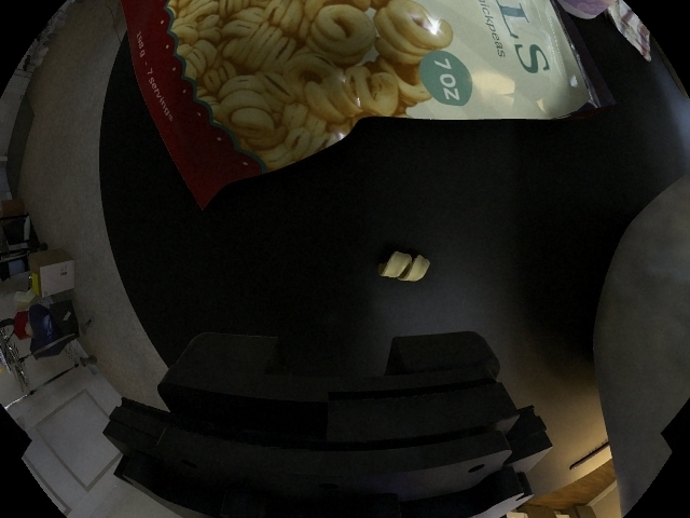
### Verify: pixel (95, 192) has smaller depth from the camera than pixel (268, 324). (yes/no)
no

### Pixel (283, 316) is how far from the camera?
approx. 0.168 m

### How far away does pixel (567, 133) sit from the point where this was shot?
approx. 0.123 m

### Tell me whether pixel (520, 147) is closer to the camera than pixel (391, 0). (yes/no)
no

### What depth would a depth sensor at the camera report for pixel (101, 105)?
approx. 0.909 m

